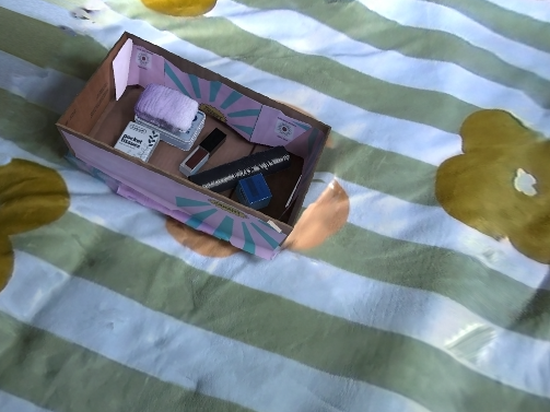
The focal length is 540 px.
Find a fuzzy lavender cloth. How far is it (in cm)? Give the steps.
Position in the image: (163, 106)
Opposite edges: (139, 96), (194, 118)
Size in the image = √((194 − 139)² + (118 − 96)²) = 59 px
Physical size ≈ 8.2 cm
Depth = focal length × physical size / size in the image = 540 × 8.2 / 59 = 75.1 cm
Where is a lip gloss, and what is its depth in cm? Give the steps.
Position in the image: (187, 164)
Opposite edges: (182, 173), (223, 132)
Size in the image = √((223 − 182)² + (173 − 132)²) = 58 px
Physical size ≈ 8.6 cm
Depth = focal length × physical size / size in the image = 540 × 8.6 / 58 = 80.1 cm
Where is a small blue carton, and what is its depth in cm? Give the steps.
Position in the image: (261, 195)
Opposite edges: (239, 199), (267, 186)
Size in the image = √((267 − 239)² + (199 − 186)²) = 31 px
Physical size ≈ 4.6 cm
Depth = focal length × physical size / size in the image = 540 × 4.6 / 31 = 80.1 cm
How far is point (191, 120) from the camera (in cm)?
75.8
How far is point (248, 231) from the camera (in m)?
0.712
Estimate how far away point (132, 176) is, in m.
0.708
